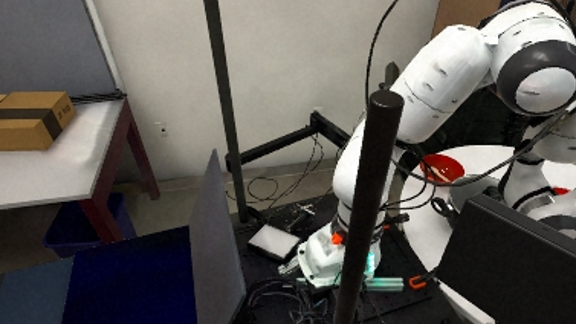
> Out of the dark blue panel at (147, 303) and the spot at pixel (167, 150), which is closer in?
The dark blue panel at (147, 303)
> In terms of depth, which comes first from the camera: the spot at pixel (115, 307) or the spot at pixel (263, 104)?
The spot at pixel (115, 307)
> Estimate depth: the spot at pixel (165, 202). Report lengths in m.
About 2.28 m
